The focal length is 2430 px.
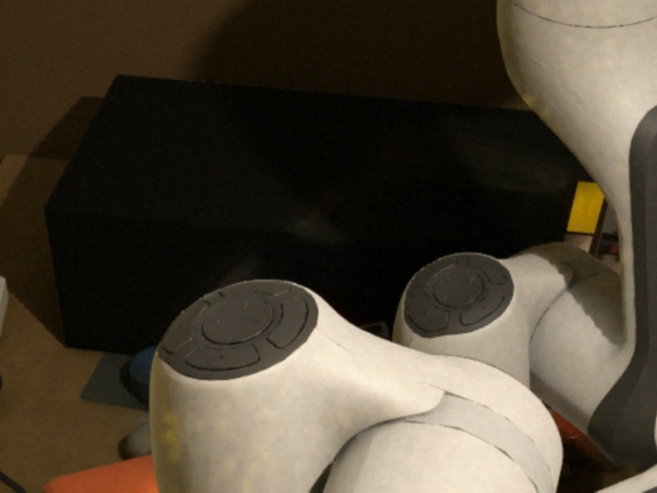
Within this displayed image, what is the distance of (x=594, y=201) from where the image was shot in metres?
1.848

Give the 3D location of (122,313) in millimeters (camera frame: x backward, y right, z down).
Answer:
(-1931, -163, 53)

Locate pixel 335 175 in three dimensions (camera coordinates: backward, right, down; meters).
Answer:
(-1.895, 0.006, -0.056)

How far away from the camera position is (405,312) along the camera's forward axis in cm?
151.5

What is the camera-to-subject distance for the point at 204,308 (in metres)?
1.052

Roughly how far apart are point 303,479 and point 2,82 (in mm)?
1163

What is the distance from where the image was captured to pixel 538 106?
1.452 metres

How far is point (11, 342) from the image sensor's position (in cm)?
198.3

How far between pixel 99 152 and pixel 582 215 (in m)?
0.391

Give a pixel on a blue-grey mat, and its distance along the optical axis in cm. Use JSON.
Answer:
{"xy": [112, 384], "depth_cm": 193.2}

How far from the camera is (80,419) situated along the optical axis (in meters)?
1.904

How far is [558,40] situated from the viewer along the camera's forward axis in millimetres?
1412

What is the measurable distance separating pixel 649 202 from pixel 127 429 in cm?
59.9

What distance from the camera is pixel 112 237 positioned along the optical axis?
6.185 feet

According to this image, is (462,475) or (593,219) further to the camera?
(593,219)

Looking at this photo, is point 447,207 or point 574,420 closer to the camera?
point 574,420

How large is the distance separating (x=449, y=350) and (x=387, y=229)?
0.352m

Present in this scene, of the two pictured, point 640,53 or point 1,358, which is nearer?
point 640,53
